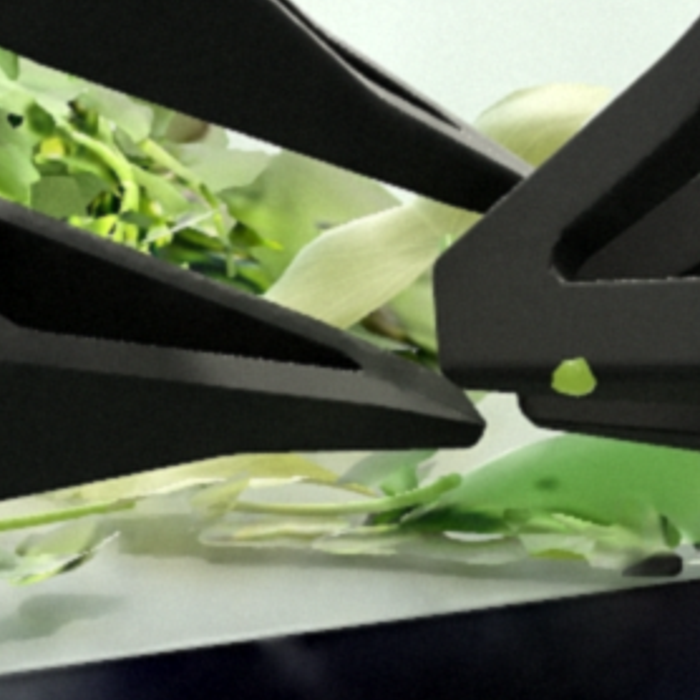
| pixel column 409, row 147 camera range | 268 mm. |
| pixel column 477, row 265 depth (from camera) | 259 mm. |
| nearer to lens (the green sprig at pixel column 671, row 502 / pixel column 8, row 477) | Pixel column 8, row 477. |
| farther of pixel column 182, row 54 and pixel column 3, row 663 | Pixel column 3, row 663. |
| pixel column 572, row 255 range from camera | 256 mm. |
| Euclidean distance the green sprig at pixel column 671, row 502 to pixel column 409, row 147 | 294 mm. |
